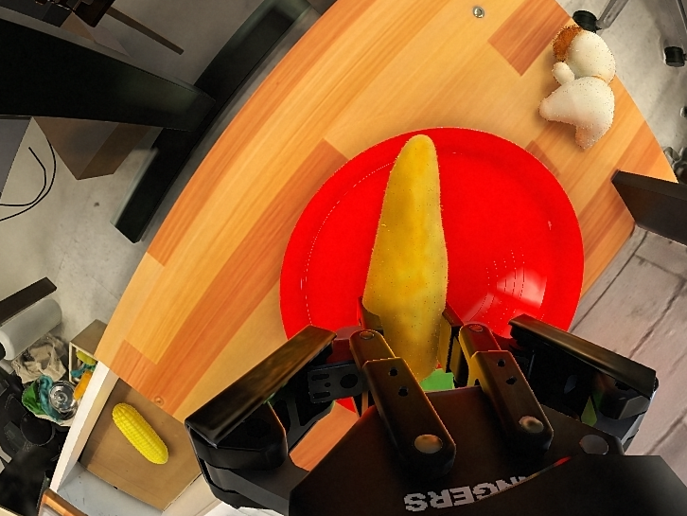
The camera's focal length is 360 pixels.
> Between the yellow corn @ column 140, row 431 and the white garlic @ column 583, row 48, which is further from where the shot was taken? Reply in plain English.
The more distant is the yellow corn.
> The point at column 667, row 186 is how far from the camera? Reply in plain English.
That's 14.6 centimetres.
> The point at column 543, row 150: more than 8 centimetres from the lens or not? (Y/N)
Y.
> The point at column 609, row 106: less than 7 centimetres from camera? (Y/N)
N.
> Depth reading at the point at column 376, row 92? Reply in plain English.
The depth is 17.8 centimetres.
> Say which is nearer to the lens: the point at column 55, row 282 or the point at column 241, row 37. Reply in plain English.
Closer: the point at column 241, row 37
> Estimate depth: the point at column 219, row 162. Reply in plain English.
Maybe 18.6 centimetres.
